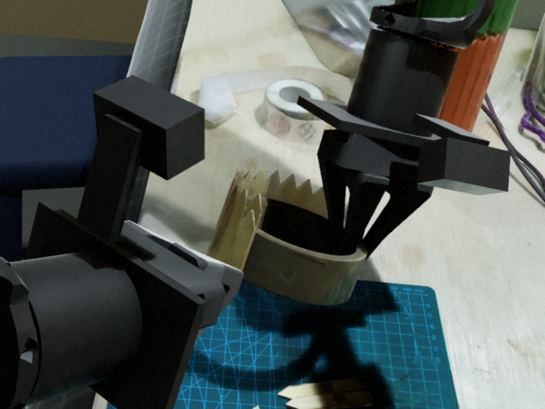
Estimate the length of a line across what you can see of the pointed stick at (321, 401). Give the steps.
True span ≈ 5.9 cm
Edges: (285, 404), (373, 398)
Span in pixels = √((373 − 285)² + (404 − 398)²) = 88 px
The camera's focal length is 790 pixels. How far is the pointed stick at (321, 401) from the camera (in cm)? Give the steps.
Depth = focal length × true span / span in pixels = 790 × 5.9 / 88 = 53.0 cm
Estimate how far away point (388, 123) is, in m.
0.476
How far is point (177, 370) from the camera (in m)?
0.326
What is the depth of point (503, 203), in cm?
70.5
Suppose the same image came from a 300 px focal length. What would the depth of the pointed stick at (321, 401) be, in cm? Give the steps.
Depth = focal length × true span / span in pixels = 300 × 5.9 / 88 = 20.1 cm
